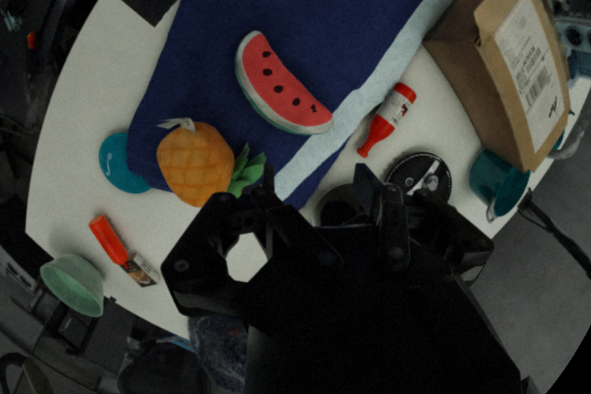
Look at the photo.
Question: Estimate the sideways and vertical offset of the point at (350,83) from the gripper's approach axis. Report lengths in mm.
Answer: right by 67, up by 54

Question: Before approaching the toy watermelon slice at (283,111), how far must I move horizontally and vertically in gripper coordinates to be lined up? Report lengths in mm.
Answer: left by 18, up by 26

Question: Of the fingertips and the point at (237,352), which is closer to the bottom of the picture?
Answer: the point at (237,352)

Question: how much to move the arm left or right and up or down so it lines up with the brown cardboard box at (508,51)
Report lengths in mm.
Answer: right by 231, up by 126

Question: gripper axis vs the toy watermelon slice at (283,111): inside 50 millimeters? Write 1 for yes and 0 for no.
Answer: 1

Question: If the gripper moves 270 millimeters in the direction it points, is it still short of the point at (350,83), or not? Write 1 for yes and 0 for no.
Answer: 0

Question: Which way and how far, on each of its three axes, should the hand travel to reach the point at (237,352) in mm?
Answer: left by 87, down by 356, forward by 24

